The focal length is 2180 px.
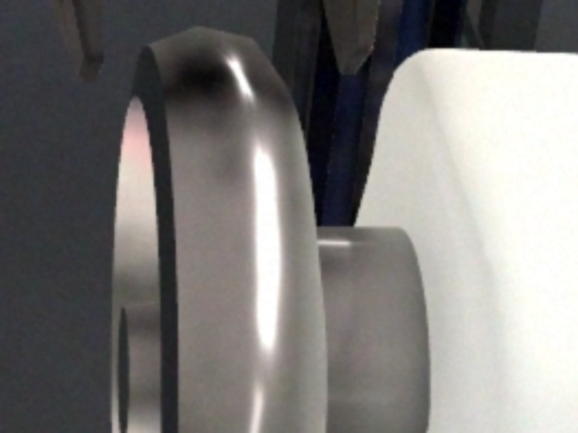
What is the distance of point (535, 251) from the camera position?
0.387 metres

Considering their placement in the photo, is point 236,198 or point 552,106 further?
point 552,106

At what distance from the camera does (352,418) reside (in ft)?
1.354

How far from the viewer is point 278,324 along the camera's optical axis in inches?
14.65

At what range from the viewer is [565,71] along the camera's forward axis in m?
0.439

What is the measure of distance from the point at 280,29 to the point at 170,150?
102.0 centimetres

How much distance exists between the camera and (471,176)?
0.405m

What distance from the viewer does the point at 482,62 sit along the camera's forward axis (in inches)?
17.29

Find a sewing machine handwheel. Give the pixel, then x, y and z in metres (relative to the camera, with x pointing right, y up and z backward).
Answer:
(273, 376), at (-0.003, -0.027, -0.370)

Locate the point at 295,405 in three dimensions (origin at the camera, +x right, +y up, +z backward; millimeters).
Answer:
(1, -32, -372)

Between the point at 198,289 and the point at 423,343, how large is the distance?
0.198 feet

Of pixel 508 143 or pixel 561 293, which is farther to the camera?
pixel 508 143

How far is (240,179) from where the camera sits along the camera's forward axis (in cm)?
38.0

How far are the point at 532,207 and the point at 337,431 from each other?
58 millimetres

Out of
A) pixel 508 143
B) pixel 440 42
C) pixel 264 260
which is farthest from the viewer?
pixel 440 42

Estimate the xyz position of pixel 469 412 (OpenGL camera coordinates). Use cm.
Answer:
(3.3, -3.5, -39.4)

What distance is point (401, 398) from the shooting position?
1.357ft
